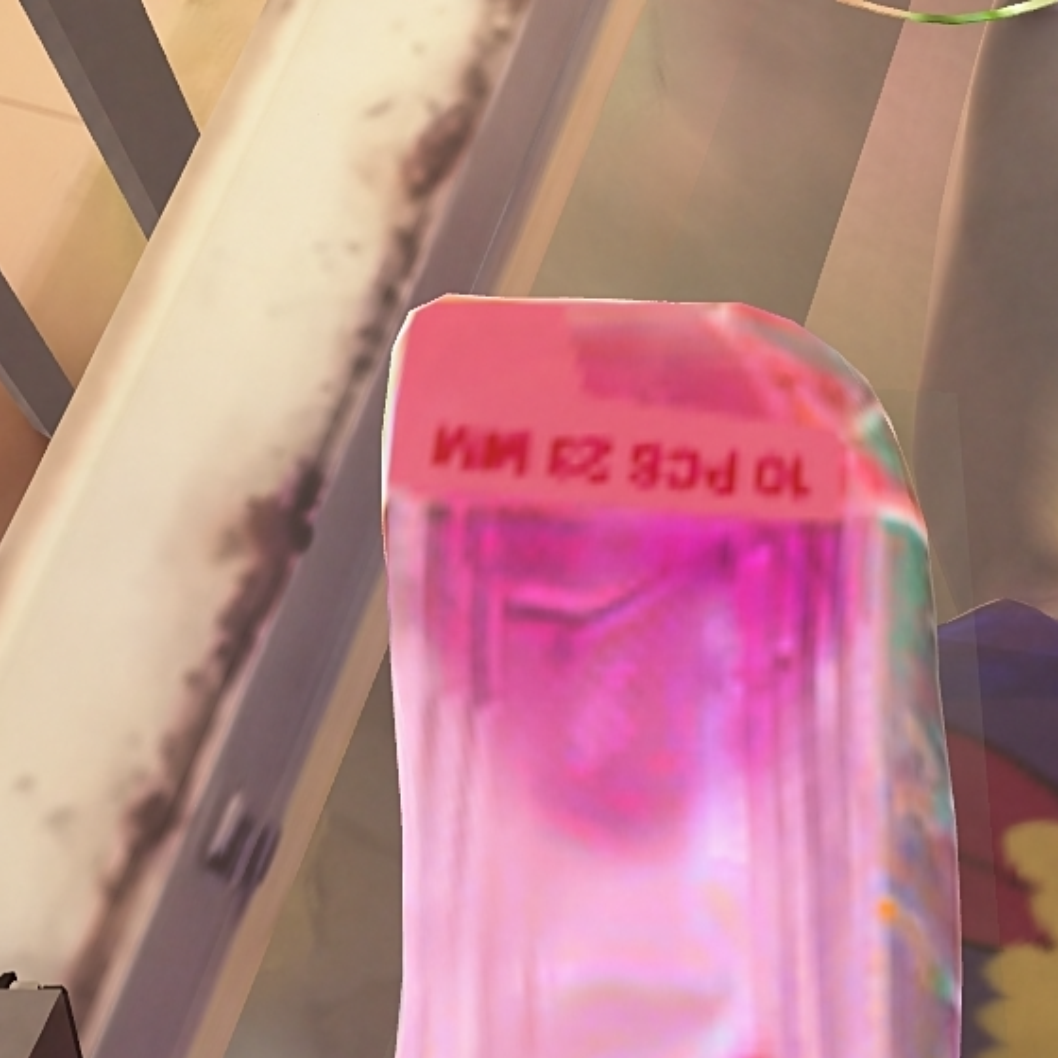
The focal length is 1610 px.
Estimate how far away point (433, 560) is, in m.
0.179
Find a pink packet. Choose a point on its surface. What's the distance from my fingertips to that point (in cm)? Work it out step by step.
Where the fingertips would meet: pixel (616, 979), depth ≈ 15.4 cm
Pink packet: pixel (628, 924), depth ≈ 16.3 cm
Forward = object depth − fingertip depth = 16.3 − 15.4 = 0.9 cm
Right of the fingertips ≈ 0.1 cm
Down from the fingertips ≈ -0.3 cm
Distance = √(forward² + right² + down²) = √(0.9² + 0.1² + (-0.3)²) = 1.0 cm
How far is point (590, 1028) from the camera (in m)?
0.160
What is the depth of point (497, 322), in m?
0.185
